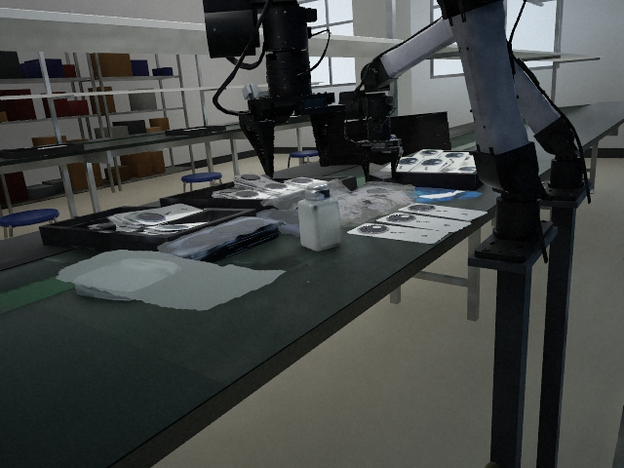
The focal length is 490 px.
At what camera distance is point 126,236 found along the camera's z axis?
0.89 meters

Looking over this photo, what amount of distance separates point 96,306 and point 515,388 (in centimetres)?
65.8

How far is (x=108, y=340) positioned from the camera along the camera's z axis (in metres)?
0.56

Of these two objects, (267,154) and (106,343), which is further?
(267,154)

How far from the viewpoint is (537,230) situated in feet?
2.37

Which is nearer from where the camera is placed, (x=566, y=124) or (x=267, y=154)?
(x=267, y=154)

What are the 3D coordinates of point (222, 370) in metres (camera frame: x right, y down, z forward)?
(-0.086, 0.133, 0.475)

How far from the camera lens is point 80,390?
46.0 cm

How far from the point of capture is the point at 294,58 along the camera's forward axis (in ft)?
2.07

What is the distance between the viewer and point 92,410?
0.43 metres

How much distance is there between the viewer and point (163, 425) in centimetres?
40.1

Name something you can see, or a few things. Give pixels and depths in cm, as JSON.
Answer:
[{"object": "translucent bag", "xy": [188, 278], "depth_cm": 69.2}, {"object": "white phone back cover", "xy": [403, 217], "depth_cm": 96.7}, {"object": "white bottle", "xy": [312, 217], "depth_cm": 79.4}]

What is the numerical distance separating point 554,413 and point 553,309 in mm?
274

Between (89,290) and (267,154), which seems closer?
(267,154)

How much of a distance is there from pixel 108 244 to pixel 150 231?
117 millimetres

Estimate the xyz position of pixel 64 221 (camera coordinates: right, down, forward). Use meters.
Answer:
(-0.578, -0.029, 1.148)

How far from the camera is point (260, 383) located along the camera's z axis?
489mm

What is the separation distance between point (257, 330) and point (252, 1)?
40.6 cm
